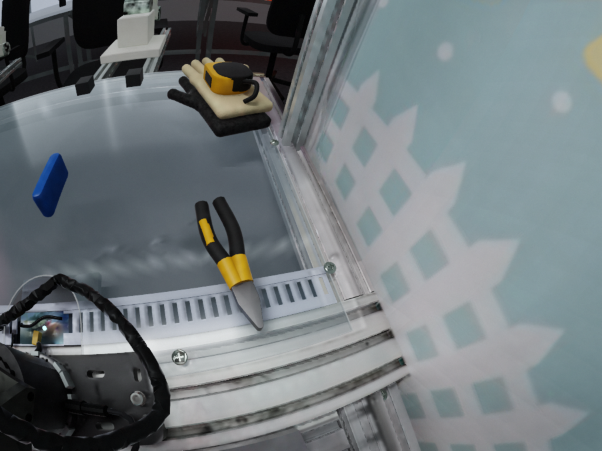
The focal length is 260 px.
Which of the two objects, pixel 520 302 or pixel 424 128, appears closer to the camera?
pixel 520 302

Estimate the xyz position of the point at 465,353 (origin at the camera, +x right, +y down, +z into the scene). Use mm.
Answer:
(119, 93, 148)

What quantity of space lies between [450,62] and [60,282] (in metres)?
0.324

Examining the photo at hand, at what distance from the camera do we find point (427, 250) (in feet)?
0.598

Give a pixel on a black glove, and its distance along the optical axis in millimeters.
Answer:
[200, 104], 331 millimeters

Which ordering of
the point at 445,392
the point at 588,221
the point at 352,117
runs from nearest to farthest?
the point at 588,221 → the point at 445,392 → the point at 352,117

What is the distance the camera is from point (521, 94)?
0.097m

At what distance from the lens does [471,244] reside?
145mm

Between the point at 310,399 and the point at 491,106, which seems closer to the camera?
the point at 491,106

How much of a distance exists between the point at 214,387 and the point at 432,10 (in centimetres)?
33.1

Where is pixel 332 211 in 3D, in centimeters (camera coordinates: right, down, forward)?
(3.6, -1.6, 29.9)

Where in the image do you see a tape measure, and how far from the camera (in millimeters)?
[232,73], 316 millimeters

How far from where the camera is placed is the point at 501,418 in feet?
0.359

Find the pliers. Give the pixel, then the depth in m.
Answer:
(240, 276), 0.203 m

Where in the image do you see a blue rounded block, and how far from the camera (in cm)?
(51, 184), 18.1 cm

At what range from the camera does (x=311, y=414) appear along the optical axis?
166mm

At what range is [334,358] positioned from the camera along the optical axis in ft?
0.681

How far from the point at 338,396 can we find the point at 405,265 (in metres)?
0.122

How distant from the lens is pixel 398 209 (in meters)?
0.208

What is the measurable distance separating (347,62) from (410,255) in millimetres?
205

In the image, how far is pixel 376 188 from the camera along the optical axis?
0.231 meters
